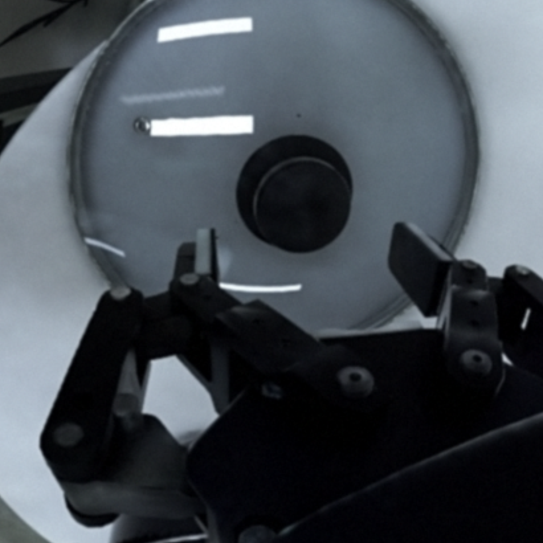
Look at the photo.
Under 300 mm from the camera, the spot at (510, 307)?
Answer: yes
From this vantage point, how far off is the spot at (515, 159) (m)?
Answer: 0.253 m
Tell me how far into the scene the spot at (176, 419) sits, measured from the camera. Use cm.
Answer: 32.3 cm
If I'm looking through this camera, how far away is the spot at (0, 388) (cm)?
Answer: 29.6 cm
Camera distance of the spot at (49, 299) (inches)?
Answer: 10.2 in
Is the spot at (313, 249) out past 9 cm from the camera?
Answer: yes
